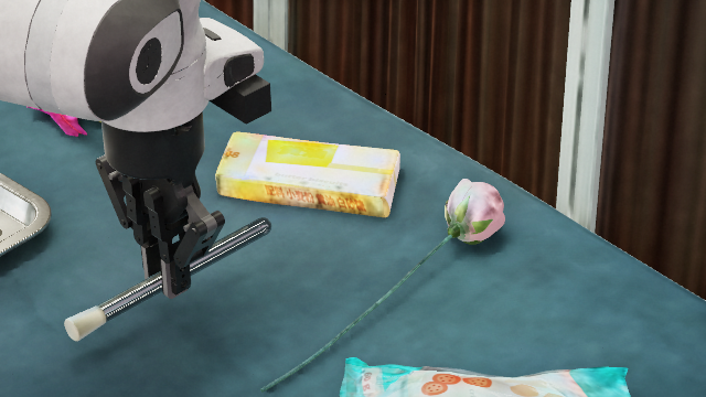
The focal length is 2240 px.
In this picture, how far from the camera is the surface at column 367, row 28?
2.19 meters
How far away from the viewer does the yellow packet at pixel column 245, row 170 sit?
1.89 meters
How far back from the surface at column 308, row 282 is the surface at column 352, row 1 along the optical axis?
0.41 meters
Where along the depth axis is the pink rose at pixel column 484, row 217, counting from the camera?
1.81 meters
